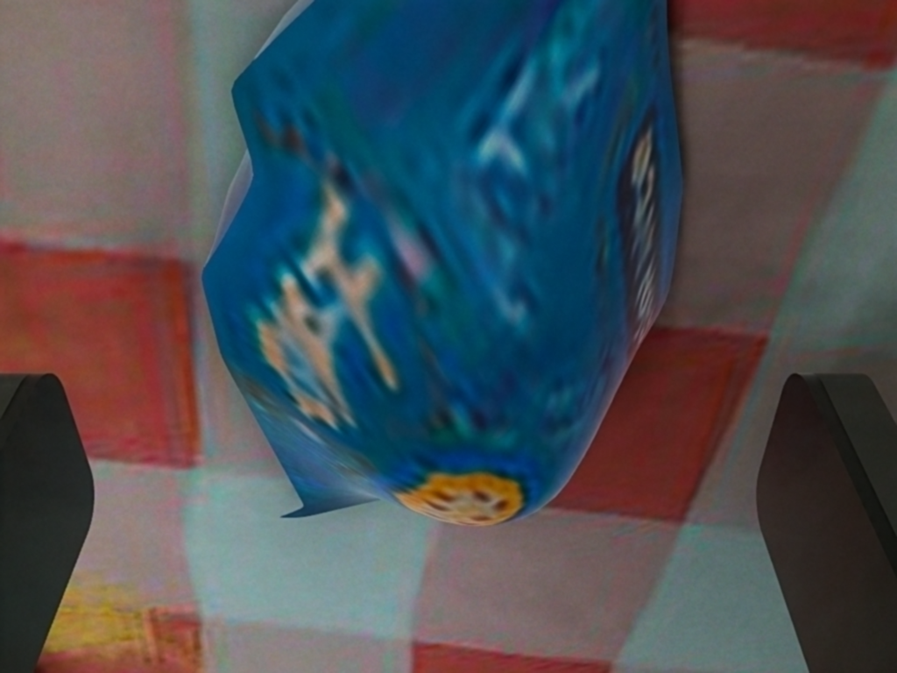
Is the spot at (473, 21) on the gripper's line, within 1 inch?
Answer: no
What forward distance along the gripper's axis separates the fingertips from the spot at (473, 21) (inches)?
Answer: ~0.6 inches
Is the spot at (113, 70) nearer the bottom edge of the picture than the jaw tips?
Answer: no
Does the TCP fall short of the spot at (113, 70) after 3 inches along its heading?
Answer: no
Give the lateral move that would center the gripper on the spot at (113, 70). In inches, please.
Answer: 1.5 inches left
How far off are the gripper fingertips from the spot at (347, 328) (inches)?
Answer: ~0.5 inches
